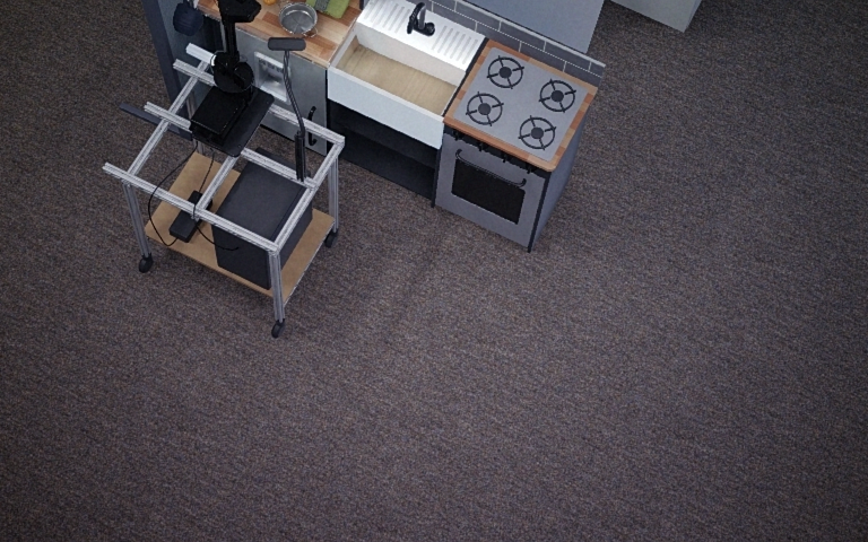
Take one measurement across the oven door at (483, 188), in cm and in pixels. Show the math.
Actual size: about 29.3 cm
Edge pixels: (439, 168), (536, 213)
Apparent size = sqrt((536 - 439)^2 + (213 - 168)^2) = 107 px
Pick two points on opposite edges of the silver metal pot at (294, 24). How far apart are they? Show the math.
Actual size: about 9.6 cm
Edge pixels: (279, 19), (316, 19)
Apparent size = 316 - 279 = 37 px
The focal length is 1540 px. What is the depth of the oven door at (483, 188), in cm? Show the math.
Distance = focal length * actual size / apparent size = 1540 * 29.3 / 107 = 421.7 cm
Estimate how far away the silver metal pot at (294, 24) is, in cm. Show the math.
Distance = focal length * actual size / apparent size = 1540 * 9.6 / 37 = 399.6 cm
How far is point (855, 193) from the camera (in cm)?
453.7
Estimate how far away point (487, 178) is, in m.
4.15
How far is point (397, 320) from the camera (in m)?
4.29
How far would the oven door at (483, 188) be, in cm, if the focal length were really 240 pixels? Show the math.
Distance = focal length * actual size / apparent size = 240 * 29.3 / 107 = 65.7 cm
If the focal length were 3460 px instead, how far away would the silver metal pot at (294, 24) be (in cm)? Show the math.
Distance = focal length * actual size / apparent size = 3460 * 9.6 / 37 = 897.7 cm
